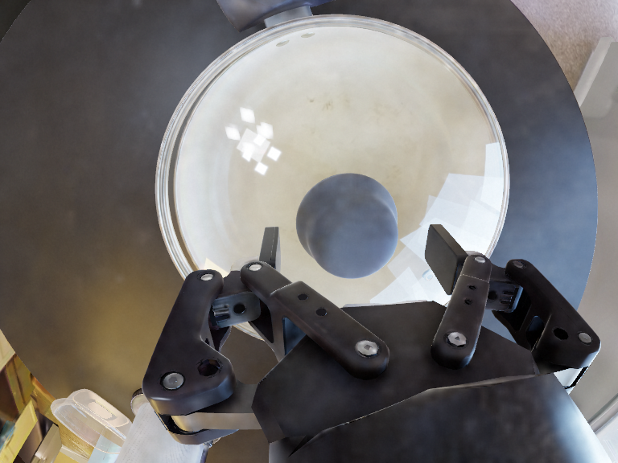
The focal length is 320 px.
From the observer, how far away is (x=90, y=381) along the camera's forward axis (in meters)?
0.435

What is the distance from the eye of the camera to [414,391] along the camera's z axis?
0.068m

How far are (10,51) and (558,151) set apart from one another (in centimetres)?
65.8

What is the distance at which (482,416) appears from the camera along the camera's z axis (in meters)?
0.035

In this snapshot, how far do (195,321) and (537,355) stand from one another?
11.1cm

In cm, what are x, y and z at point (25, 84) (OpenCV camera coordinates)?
(-33.0, -17.1, 23.6)

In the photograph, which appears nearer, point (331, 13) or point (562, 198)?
point (331, 13)

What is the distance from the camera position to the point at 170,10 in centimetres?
22.2

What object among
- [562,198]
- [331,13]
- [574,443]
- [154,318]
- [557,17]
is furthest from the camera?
[557,17]

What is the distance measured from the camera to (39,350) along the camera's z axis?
0.412m

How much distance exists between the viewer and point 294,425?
6.1 centimetres

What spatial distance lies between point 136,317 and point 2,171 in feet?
0.917

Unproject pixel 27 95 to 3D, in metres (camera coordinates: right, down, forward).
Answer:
(-0.326, -0.158, 0.241)

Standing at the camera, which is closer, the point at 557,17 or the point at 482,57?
the point at 482,57

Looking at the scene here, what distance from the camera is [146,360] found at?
15.69 inches

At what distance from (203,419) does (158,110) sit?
0.276 m

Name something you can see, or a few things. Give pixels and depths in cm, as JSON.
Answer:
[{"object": "clear plastic food container", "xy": [98, 426], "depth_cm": 49.2}]

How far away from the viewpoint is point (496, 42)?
0.760 feet
